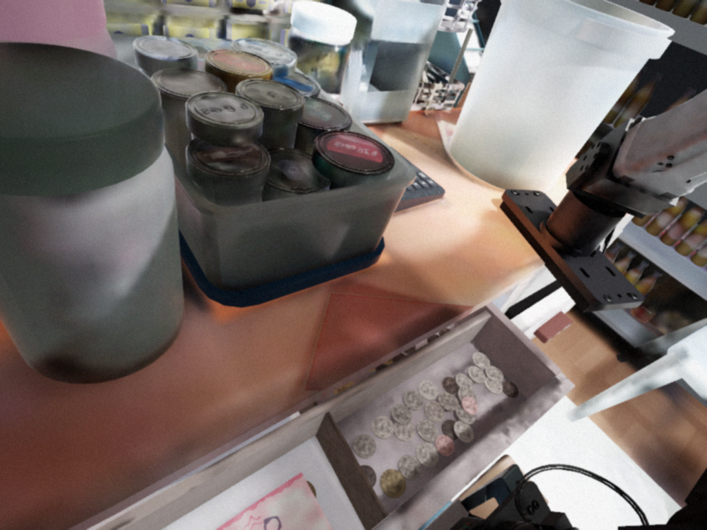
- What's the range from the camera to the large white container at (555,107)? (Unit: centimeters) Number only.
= 48.9
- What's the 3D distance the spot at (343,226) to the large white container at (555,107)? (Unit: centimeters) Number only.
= 33.3
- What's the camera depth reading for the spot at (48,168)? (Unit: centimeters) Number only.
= 15.5
